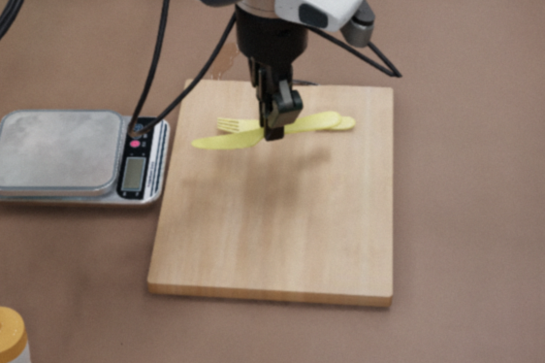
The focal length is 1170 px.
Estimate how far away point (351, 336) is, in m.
1.19
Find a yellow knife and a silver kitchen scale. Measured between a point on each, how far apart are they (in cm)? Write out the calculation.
Yellow knife: at (234, 138), depth ≈ 130.9 cm
Silver kitchen scale: at (54, 164), depth ≈ 133.1 cm
Offset across the image ≈ 20.6 cm
Depth offset = 133.1 - 130.9 = 2.2 cm
Straight-line distance = sqrt(offset across the image^2 + depth offset^2) = sqrt(20.6^2 + 2.2^2) = 20.7 cm
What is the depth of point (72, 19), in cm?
157.4
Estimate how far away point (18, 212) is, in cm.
132.6
